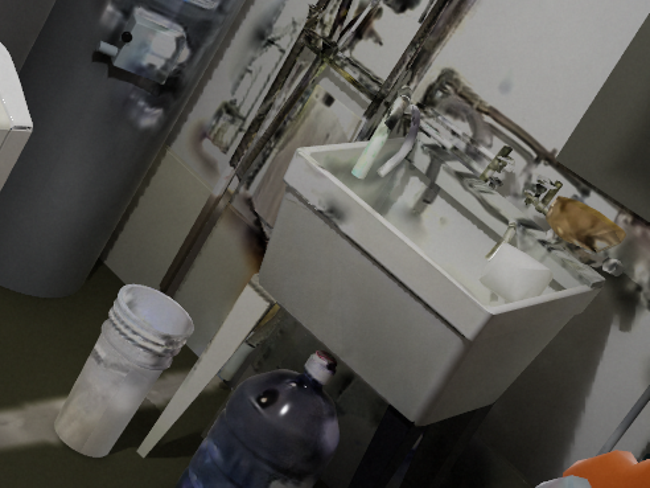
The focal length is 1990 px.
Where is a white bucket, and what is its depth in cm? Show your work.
Pixel: (139, 328)
Endpoints: (82, 453), (165, 294)
Size in the image = √((165 - 82)² + (453 - 294)²) = 179 px
True size ≈ 40.2 cm
Distance = focal length · true size / size in the image = 1990 · 40.2 / 179 = 446.9 cm
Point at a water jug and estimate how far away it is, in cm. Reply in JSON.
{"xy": [241, 409], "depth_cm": 432.4}
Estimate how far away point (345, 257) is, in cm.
416.4
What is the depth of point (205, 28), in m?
4.71
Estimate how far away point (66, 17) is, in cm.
470.4
